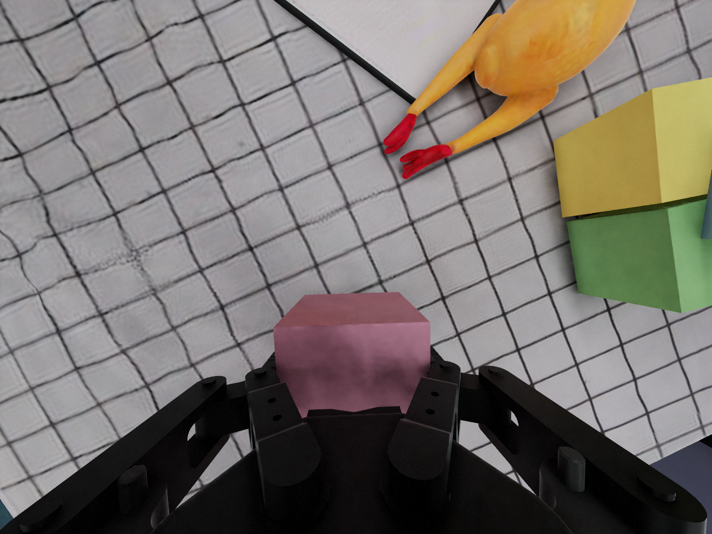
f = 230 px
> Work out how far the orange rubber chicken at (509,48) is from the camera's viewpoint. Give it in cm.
16.3 centimeters.
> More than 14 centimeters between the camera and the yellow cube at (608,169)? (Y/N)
Y.
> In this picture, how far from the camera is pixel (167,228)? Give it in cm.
21.3 centimeters.
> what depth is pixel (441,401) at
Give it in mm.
71 millimeters.
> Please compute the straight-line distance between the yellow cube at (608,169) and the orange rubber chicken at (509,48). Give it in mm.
115 millimeters.
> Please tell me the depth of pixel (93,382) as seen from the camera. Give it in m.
0.219 meters.
